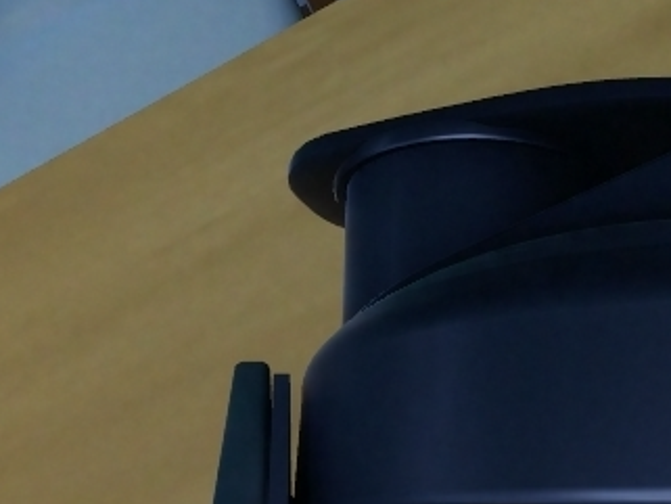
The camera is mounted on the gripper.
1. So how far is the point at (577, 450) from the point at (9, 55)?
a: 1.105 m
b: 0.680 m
b
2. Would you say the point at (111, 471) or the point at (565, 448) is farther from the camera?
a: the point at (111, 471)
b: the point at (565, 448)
a
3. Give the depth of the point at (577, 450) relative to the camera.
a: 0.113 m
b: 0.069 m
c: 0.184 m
b
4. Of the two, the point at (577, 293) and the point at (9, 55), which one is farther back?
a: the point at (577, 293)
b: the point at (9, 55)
b
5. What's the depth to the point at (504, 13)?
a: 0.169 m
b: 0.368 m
b
